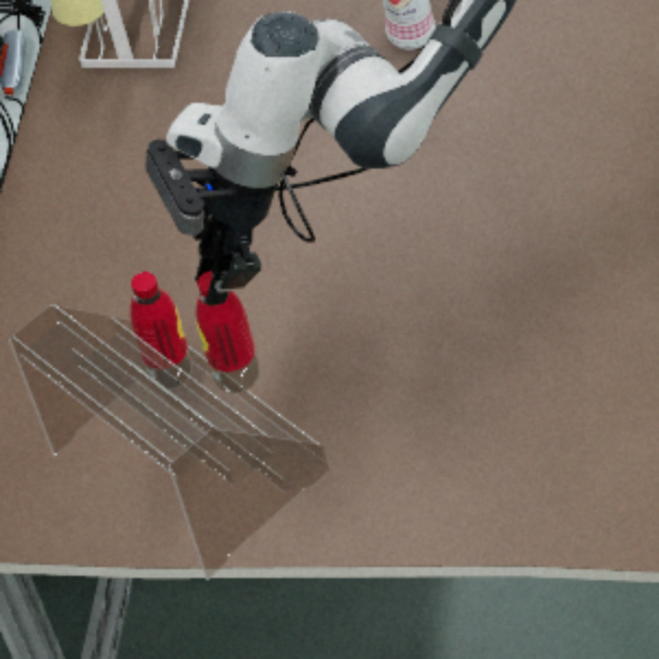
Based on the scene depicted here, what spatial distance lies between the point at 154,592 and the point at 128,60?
0.831m

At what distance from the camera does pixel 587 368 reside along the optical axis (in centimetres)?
324.0

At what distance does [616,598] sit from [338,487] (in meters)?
0.830

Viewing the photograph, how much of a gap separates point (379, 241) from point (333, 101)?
625 mm

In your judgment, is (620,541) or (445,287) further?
(445,287)

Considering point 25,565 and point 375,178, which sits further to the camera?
point 375,178

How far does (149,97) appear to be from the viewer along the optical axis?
3624 mm

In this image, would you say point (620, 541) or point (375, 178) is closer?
point (620, 541)

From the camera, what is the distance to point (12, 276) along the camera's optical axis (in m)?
3.458

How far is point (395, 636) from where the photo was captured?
389.1 centimetres

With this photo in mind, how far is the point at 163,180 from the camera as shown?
284.6cm

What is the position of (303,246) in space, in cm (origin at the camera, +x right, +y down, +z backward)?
(-3.3, -10.6, -342.3)

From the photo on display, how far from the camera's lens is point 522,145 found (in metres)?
3.479

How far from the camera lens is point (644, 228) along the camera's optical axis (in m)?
3.364

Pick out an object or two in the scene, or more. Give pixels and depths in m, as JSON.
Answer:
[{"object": "clear acrylic stand", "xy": [79, 371], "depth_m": 3.086}]

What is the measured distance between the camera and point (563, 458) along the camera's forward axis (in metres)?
3.163

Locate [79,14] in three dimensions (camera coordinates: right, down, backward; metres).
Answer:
(-0.332, -0.420, -3.594)

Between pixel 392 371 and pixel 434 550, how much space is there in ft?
0.889
